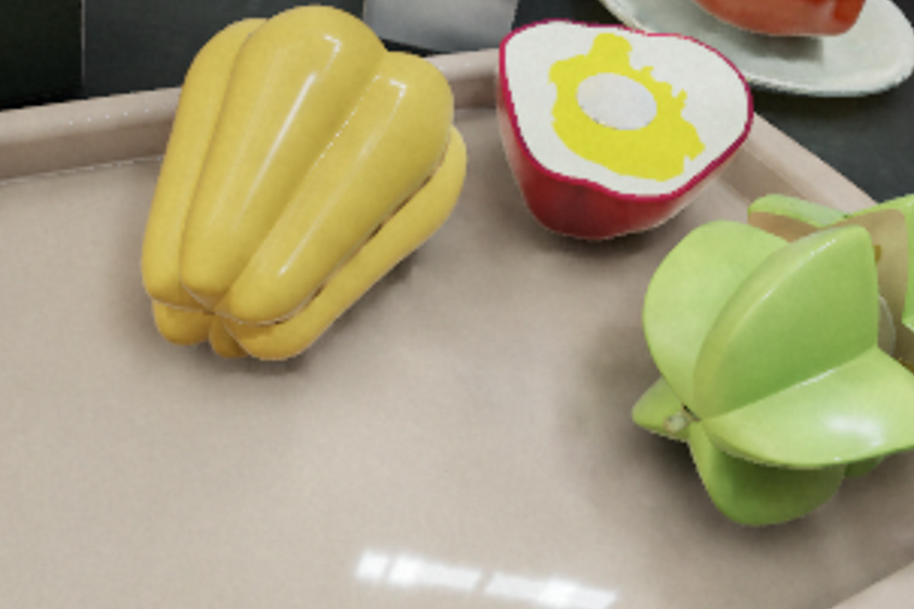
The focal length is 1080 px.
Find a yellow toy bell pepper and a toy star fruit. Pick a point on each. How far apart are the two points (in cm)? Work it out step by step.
Yellow toy bell pepper: pixel (289, 183), depth ≈ 16.7 cm
Toy star fruit: pixel (718, 310), depth ≈ 16.4 cm
Offset across the image ≈ 6.8 cm
Depth offset = 16.7 − 16.4 = 0.3 cm
Total distance = √(offset across the image² + depth offset²) = √(6.8² + 0.3²) = 6.8 cm
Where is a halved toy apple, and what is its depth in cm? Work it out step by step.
Position in the image: (603, 165)
Edges: (499, 128), (750, 128)
Size in pixels = 750 − 499 = 251 px
Physical size ≈ 5.1 cm
Distance from the camera = focal length × physical size / size in pixels = 1080 × 5.1 / 251 = 21.9 cm
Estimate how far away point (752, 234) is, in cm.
17.7
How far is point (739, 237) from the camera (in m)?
0.176
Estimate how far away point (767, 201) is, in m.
0.191
